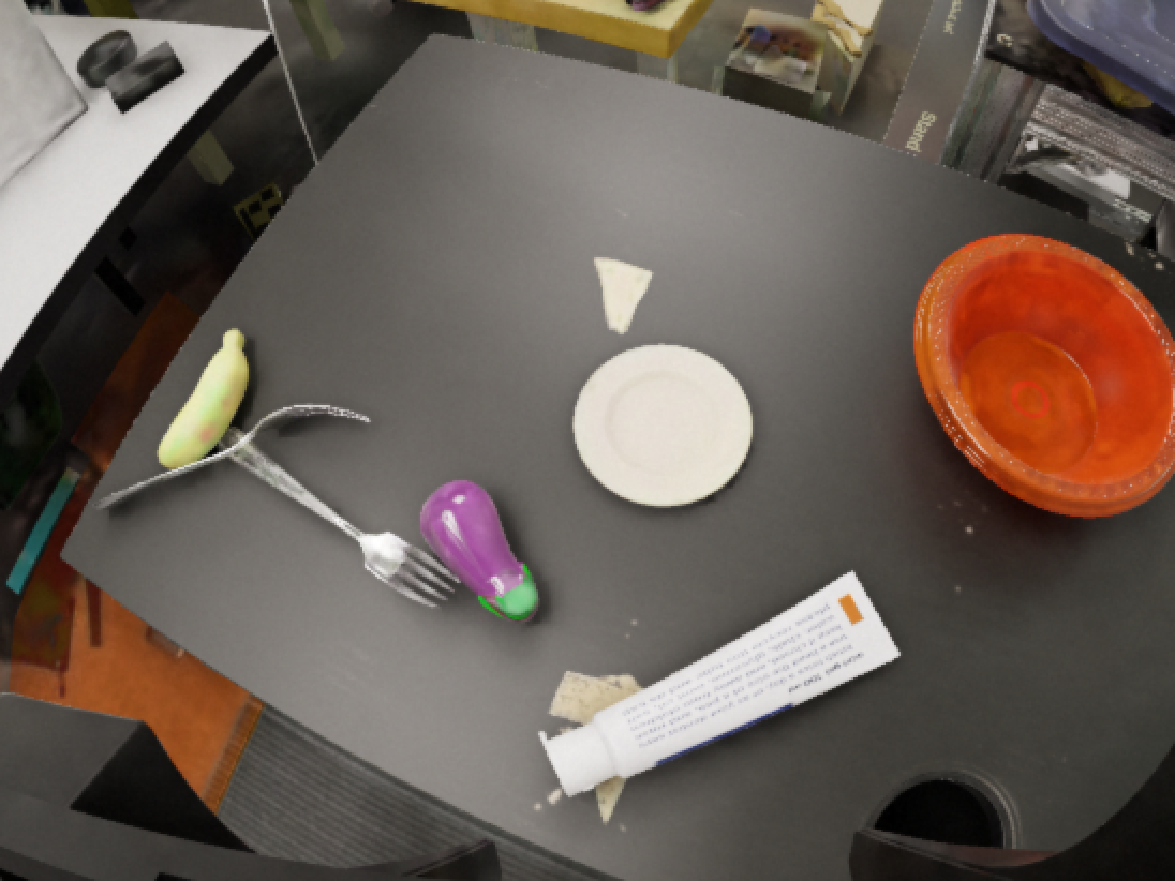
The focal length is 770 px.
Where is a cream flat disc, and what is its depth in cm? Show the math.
Pixel: (667, 438)
Opposite edges: (575, 425), (752, 425)
Span in the image = 752 − 575 = 177 px
Real span ≈ 9.6 cm
Depth = focal length × real span ÷ span in the image = 770 × 9.6 ÷ 177 = 41.8 cm
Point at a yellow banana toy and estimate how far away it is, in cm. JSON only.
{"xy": [191, 442], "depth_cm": 39.1}
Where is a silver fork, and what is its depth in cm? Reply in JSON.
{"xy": [376, 547], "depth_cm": 38.8}
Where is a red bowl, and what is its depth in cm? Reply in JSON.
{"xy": [1096, 380], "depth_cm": 42.9}
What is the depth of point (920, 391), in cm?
43.1
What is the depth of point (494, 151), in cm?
51.7
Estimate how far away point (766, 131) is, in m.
0.53
